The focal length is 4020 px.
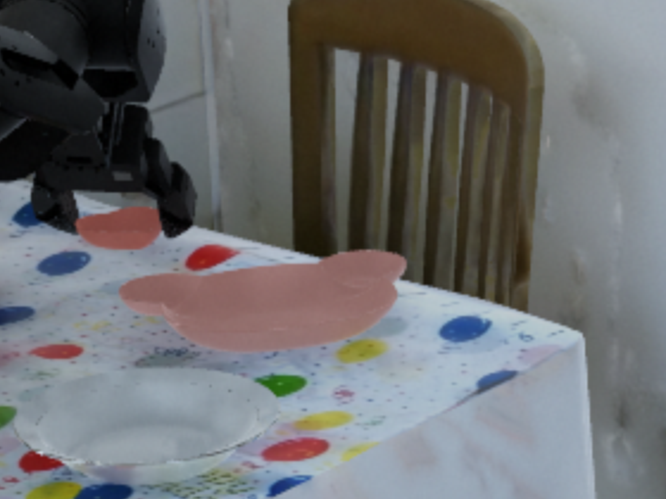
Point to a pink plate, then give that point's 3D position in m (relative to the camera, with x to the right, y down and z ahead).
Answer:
(355, 305), at (0.018, 0.045, 3.244)

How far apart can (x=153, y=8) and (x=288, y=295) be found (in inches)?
15.64

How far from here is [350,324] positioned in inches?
124.10

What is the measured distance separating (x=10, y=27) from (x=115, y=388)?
32.4 centimetres

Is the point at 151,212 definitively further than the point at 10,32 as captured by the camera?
Yes

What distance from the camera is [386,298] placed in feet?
10.553

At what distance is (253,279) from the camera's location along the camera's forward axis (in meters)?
3.273

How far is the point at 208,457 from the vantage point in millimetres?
2878

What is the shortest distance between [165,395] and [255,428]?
12.2 cm

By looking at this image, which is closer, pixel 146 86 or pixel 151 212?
pixel 146 86

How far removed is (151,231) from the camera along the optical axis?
10.575ft

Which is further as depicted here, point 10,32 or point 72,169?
point 72,169

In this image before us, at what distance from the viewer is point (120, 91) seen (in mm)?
2983

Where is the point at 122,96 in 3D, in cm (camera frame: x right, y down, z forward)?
(-15.6, -11.4, 298.3)

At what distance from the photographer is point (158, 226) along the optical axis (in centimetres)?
323.4

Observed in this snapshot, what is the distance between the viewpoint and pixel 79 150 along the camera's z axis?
3.060m

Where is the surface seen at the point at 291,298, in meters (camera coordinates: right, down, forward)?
(-0.034, 0.040, 3.269)

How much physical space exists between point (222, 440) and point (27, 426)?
14.5 cm
